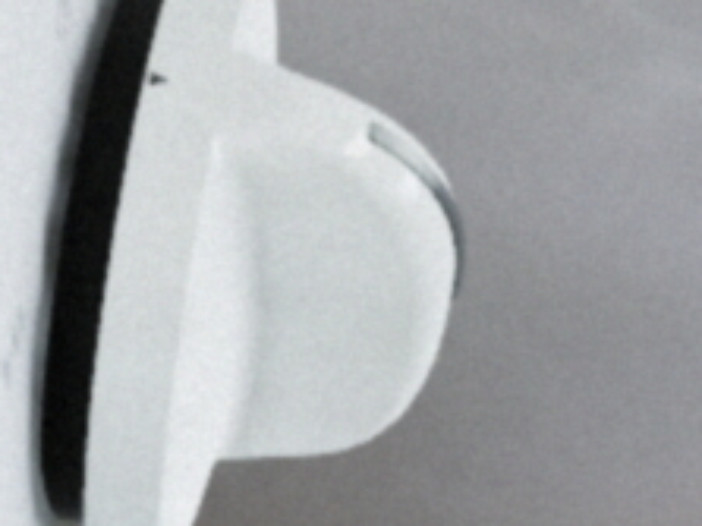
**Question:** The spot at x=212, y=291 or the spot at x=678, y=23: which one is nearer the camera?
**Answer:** spot at x=212, y=291

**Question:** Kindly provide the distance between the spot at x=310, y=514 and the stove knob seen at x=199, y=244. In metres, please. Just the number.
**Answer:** 0.721

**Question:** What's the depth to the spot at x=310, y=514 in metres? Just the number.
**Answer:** 0.839

